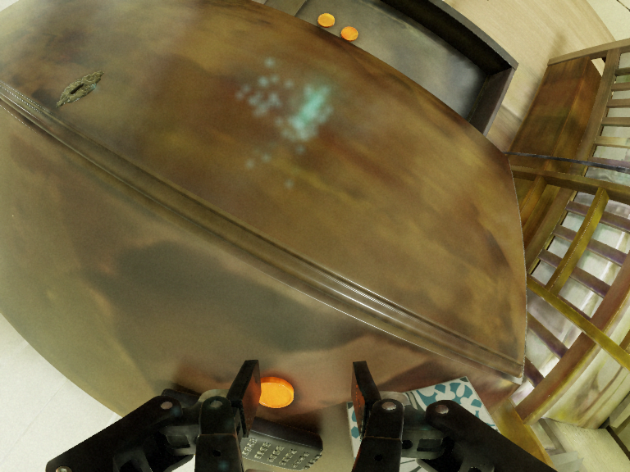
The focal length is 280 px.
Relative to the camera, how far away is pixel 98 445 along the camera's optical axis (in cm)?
4.7

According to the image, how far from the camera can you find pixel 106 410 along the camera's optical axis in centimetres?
22.5

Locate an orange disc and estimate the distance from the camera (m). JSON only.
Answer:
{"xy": [282, 391], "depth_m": 0.185}

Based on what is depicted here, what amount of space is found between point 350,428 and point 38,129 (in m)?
0.344

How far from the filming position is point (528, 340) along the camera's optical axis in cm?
62.9

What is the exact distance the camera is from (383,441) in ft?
0.198

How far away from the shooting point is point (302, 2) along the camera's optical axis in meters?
0.404

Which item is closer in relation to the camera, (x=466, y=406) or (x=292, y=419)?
(x=466, y=406)

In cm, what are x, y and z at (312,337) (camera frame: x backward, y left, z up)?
(-17.8, 0.1, -6.8)

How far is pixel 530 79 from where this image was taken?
101.5cm

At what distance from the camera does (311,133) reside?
21.3cm

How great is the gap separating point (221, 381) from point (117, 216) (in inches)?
5.74

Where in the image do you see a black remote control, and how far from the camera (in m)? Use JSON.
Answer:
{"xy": [277, 447], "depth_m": 0.183}

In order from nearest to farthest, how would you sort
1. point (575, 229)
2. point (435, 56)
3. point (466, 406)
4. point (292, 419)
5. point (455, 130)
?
point (466, 406)
point (292, 419)
point (455, 130)
point (435, 56)
point (575, 229)

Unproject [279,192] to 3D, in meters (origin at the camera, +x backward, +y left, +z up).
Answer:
(-0.178, 0.023, 0.028)

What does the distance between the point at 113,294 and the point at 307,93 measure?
9.39 inches

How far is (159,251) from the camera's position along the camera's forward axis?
16.0 centimetres

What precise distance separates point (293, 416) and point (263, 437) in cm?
3.3
